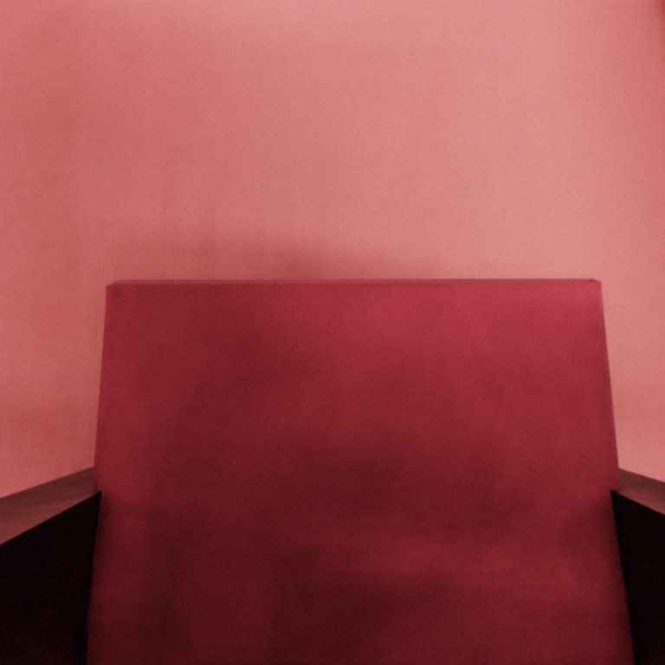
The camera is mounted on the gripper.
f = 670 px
The distance from the camera to the surface at column 572, row 40 comes out to 194 millimeters.
In this image, the depth of the surface at column 348, row 406 is roughly 73 millimeters.
Measured from the camera, the surface at column 433, row 243 is 181 millimeters away.
As for the surface at column 242, row 502 and the surface at column 66, row 116, the farther away is the surface at column 66, row 116.
Measured point to point, the surface at column 66, row 116 and the surface at column 572, row 40 are 145 millimeters apart.
